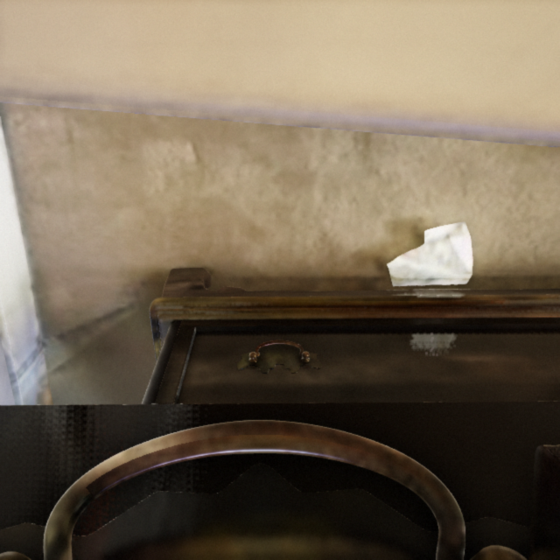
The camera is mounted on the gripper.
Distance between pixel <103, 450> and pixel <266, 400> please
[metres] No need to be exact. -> 0.48
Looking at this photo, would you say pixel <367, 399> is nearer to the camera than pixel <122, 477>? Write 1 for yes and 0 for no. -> 0
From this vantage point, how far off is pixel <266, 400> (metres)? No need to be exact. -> 0.57
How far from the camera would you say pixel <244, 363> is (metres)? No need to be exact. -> 0.63
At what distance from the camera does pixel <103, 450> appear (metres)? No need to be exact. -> 0.10
